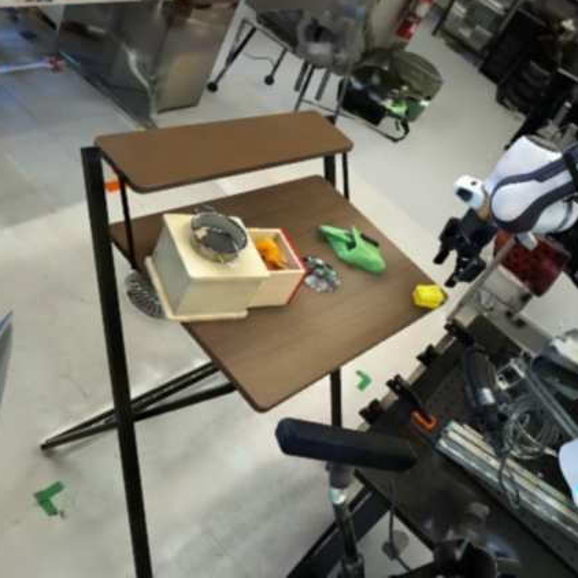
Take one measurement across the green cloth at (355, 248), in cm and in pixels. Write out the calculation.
Actual span ≈ 16.3 cm
Edge pixels: (322, 226), (384, 267)
Apparent span = √((384 - 322)² + (267 - 226)²) = 74 px
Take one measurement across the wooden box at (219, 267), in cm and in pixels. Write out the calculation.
Actual span ≈ 27.9 cm
Edge pixels: (146, 267), (305, 267)
Apparent span = 305 - 146 = 159 px
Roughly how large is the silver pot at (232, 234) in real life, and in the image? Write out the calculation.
Actual span ≈ 9.4 cm
Edge pixels: (190, 225), (243, 249)
Apparent span = √((243 - 190)² + (249 - 225)²) = 58 px
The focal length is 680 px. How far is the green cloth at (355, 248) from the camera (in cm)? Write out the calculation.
Depth = focal length × actual span / apparent span = 680 × 16.3 / 74 = 149.8 cm
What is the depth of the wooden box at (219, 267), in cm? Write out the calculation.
Depth = focal length × actual span / apparent span = 680 × 27.9 / 159 = 119.3 cm
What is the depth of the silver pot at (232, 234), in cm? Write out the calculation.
Depth = focal length × actual span / apparent span = 680 × 9.4 / 58 = 110.2 cm
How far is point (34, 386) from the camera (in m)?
1.74
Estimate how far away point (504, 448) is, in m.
1.15
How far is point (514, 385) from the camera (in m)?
1.37
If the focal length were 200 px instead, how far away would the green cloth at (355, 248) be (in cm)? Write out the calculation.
Depth = focal length × actual span / apparent span = 200 × 16.3 / 74 = 44.1 cm
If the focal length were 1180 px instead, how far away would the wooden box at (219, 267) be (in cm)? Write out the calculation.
Depth = focal length × actual span / apparent span = 1180 × 27.9 / 159 = 207.1 cm
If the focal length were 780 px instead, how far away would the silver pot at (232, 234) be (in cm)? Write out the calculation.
Depth = focal length × actual span / apparent span = 780 × 9.4 / 58 = 126.4 cm
